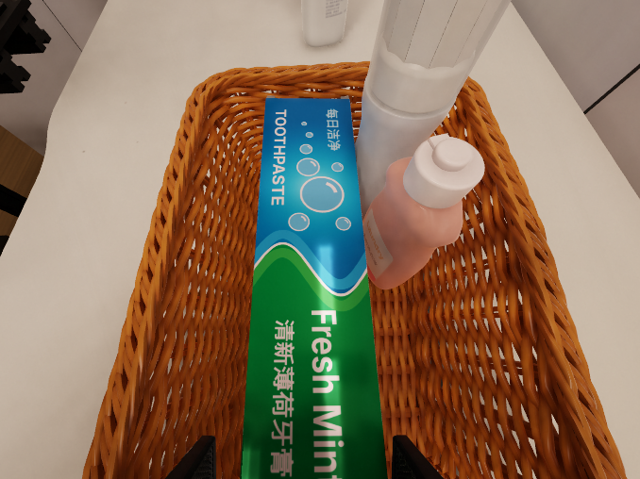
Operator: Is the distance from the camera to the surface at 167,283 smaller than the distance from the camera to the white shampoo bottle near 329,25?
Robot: yes
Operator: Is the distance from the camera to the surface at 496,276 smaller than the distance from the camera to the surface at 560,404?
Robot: no
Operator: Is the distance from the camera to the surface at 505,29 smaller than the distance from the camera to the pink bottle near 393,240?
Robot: no
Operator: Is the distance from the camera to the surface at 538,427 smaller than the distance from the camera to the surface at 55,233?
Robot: yes
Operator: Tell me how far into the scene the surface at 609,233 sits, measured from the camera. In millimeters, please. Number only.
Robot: 234
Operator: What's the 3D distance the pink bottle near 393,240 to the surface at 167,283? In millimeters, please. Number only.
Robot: 117
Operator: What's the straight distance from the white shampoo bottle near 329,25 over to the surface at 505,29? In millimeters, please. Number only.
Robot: 239
